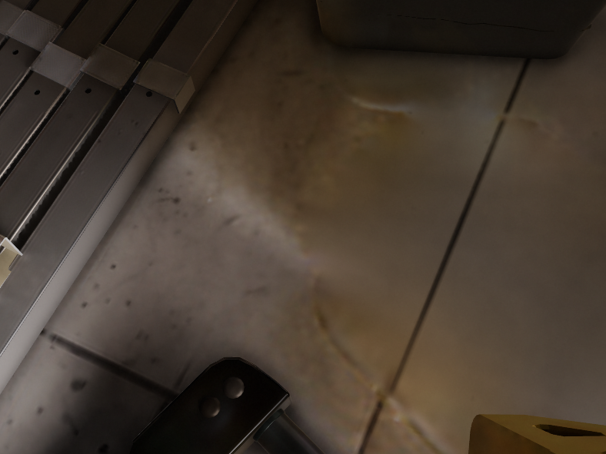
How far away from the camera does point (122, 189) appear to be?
1.153ft

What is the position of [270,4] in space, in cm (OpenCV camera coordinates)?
(-1.9, -13.2, 40.8)

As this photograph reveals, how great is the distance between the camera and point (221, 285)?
344 mm

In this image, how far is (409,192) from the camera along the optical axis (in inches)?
14.18

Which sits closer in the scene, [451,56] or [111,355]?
[111,355]

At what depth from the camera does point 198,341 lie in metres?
0.333

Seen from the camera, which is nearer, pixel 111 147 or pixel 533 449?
pixel 533 449

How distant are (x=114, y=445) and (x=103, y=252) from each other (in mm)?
97

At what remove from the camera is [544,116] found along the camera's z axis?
0.375 m

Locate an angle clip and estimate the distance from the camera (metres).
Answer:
(64,62), 0.366 metres

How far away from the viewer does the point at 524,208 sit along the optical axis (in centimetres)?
35.5

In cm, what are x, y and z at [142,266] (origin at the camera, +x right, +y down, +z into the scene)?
(-8.2, 2.0, 34.9)

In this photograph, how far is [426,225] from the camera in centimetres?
35.3

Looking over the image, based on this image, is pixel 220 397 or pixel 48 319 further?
pixel 48 319

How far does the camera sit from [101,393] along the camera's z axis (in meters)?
0.325

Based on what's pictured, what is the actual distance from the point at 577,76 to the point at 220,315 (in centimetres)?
23.3

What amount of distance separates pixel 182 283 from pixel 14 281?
0.262 feet

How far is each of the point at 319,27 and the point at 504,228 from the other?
15.6 cm
